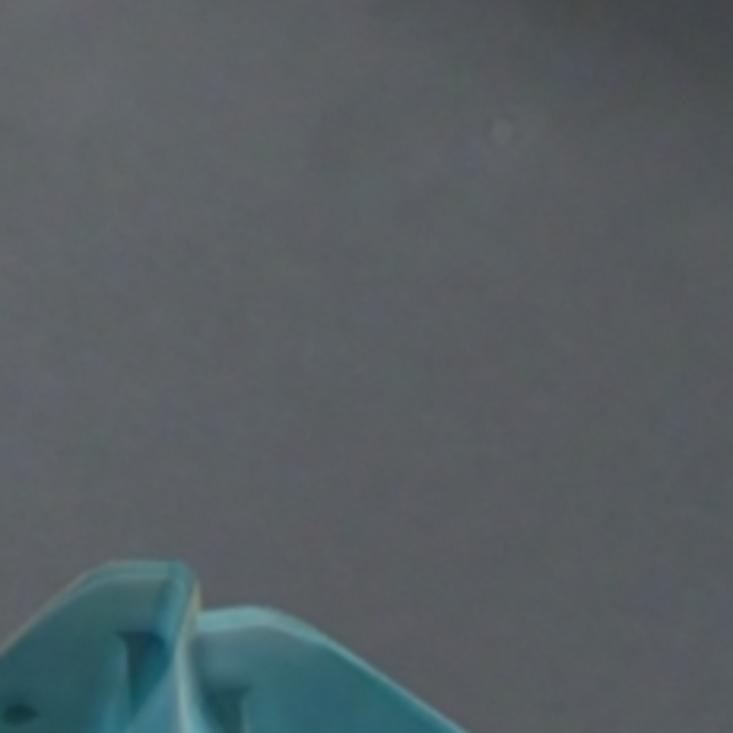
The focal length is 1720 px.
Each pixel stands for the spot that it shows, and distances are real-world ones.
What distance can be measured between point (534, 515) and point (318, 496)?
0.091ft

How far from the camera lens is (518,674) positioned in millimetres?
241

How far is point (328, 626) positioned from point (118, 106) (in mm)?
92

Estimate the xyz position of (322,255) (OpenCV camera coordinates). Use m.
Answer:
(-0.005, -0.012, 0.188)

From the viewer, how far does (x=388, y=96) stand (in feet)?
0.555

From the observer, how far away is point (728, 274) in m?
0.177

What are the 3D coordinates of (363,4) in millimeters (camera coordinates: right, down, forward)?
(0, -34, 162)

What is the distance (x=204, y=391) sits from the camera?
0.688 feet

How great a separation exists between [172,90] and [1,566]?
0.099 meters

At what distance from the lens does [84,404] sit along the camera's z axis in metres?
0.217

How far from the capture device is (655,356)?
189mm

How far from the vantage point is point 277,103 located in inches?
6.81

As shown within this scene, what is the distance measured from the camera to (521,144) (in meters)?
0.170

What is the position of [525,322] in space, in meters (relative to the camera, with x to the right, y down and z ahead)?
(0.017, -0.005, 0.189)

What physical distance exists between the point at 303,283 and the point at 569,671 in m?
0.076

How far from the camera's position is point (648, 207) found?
17.3cm

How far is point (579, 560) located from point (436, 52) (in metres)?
0.080
